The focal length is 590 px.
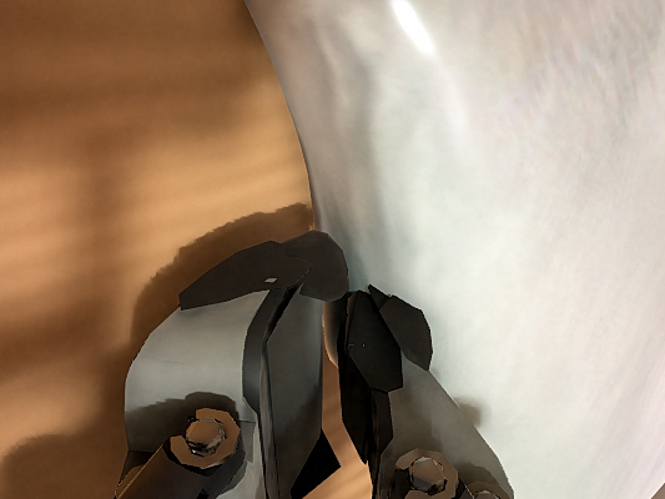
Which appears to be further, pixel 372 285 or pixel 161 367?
pixel 372 285

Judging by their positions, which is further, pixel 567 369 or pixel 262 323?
pixel 567 369

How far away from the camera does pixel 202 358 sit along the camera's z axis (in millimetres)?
83

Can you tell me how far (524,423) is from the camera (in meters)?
0.127

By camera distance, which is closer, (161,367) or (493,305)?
(161,367)

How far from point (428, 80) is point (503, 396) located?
66mm

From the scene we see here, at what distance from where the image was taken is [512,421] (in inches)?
4.90

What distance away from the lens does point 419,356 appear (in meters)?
0.102

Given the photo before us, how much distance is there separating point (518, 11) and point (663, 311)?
0.085 m

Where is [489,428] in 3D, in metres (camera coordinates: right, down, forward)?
(0.033, 0.038, 0.124)

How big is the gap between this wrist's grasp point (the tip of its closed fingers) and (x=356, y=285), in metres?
0.011

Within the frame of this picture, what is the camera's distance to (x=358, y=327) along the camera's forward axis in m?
0.114

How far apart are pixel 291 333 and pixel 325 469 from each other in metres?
0.043

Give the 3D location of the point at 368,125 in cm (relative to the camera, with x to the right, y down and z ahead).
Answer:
(0.6, -2.1, 9.8)

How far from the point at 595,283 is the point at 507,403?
3.0 cm

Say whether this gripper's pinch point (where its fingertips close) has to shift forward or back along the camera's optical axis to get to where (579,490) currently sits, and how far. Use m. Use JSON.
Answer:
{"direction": "forward", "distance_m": 0.019}

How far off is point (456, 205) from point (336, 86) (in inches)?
1.10

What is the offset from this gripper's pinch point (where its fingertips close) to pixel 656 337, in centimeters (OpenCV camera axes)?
(7.6, 0.9, 0.8)

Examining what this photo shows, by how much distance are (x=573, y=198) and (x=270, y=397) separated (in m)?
0.065

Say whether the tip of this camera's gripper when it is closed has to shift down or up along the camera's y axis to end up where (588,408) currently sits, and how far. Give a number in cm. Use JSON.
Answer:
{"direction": "down", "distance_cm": 2.5}

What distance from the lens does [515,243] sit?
105 millimetres

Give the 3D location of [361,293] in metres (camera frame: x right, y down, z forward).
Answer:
(0.006, 0.009, 0.121)

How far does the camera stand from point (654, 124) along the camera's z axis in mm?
115

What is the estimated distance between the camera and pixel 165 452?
0.075 metres

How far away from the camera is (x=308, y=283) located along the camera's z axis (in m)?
0.093
